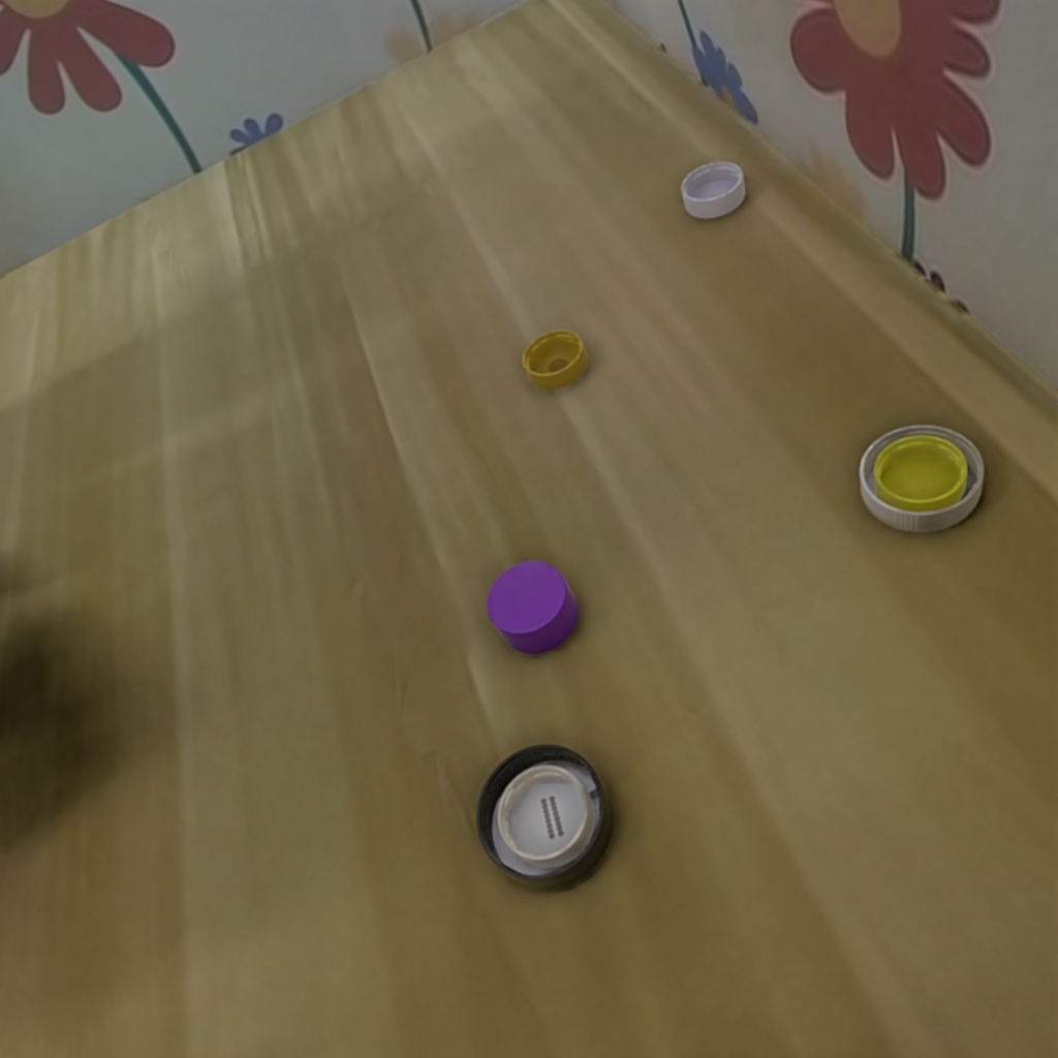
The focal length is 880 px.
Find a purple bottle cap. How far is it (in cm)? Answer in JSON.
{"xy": [548, 620], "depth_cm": 31.6}
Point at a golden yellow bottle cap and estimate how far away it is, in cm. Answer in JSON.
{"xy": [543, 364], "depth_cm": 41.9}
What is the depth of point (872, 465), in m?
0.33
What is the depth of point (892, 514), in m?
0.30
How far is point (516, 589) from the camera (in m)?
0.33
